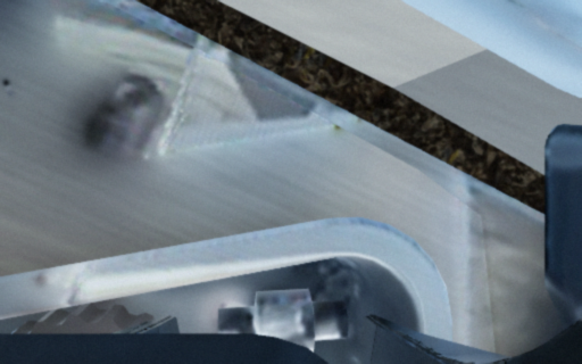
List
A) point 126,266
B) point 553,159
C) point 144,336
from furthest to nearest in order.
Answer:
point 553,159
point 126,266
point 144,336

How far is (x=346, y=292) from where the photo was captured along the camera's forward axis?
0.551 feet

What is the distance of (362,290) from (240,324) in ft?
0.142

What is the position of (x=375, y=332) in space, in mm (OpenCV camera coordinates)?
(21, 38, 116)

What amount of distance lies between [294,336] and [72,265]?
0.070 m

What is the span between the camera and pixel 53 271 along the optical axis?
4.60 inches

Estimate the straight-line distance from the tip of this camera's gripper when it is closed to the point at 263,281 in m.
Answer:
0.034

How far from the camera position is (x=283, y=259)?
0.121 meters

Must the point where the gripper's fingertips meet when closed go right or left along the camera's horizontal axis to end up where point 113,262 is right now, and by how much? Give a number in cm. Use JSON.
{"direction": "left", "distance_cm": 3.9}

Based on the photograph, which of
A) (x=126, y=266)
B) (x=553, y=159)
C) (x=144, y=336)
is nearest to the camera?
(x=144, y=336)

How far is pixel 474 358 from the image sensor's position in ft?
0.237

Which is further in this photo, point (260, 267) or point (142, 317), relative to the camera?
point (142, 317)

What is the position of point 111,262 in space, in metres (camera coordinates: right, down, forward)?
(-0.046, 0.021, 0.117)

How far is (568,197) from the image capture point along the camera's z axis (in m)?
0.157

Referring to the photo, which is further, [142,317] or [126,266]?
[142,317]

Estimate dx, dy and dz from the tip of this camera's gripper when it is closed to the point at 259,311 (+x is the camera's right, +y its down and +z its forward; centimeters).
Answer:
(-0.4, 0.5, 1.6)

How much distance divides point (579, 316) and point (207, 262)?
0.133m

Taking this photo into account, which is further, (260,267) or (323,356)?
(323,356)

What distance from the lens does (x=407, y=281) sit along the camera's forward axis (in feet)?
0.411

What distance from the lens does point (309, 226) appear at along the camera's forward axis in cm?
12.1

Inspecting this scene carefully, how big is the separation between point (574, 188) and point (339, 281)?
0.087 metres

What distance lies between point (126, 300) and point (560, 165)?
0.158 m

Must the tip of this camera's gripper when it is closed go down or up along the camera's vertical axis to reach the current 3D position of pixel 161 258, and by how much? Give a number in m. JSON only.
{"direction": "up", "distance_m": 0.017}

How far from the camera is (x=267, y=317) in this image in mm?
147

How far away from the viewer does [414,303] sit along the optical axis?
0.127 m

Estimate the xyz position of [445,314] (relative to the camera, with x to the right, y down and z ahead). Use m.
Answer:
(0.042, 0.036, 0.126)
